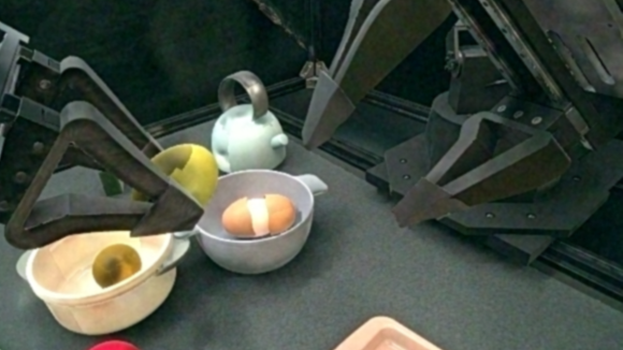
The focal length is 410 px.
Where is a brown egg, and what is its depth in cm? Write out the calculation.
Pixel: (240, 212)
Edges: (233, 204), (241, 237)
Apparent span = √((241 - 233)² + (237 - 204)²) = 34 px
Actual span ≈ 3.4 cm
Depth = focal length · actual span / apparent span = 410 · 3.4 / 34 = 41.0 cm
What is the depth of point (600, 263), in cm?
35.0
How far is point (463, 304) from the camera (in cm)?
34.1
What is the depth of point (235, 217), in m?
0.405
